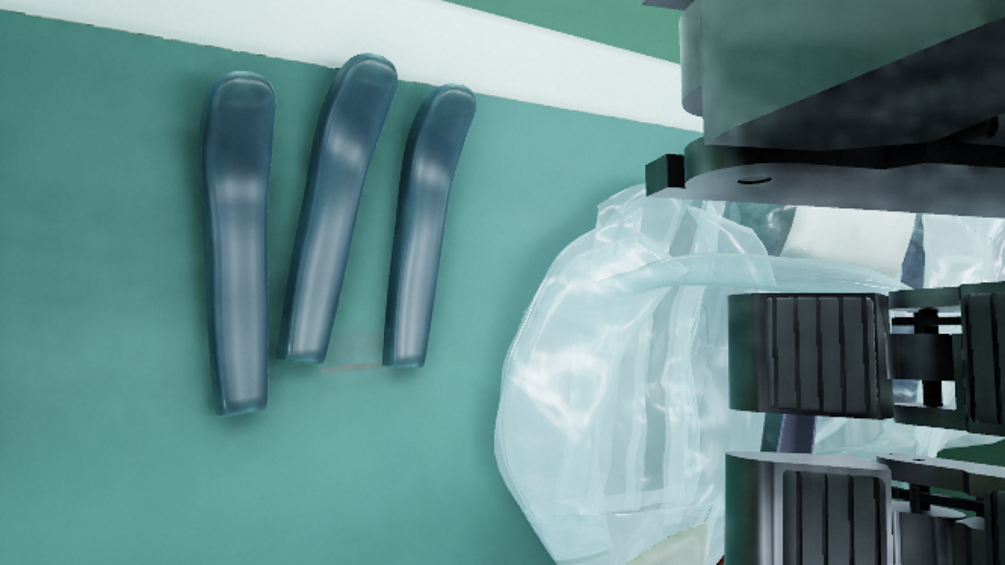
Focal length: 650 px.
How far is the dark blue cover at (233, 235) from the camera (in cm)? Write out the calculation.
Real span ≈ 12.7 cm
Edges: (229, 415), (238, 71)
Span in the image = √((238 - 229)² + (415 - 71)²) = 344 px
Depth = focal length × real span / span in the image = 650 × 12.7 / 344 = 24.0 cm
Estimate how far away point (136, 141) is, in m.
0.235
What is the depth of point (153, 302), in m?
0.240
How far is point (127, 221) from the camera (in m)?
0.234
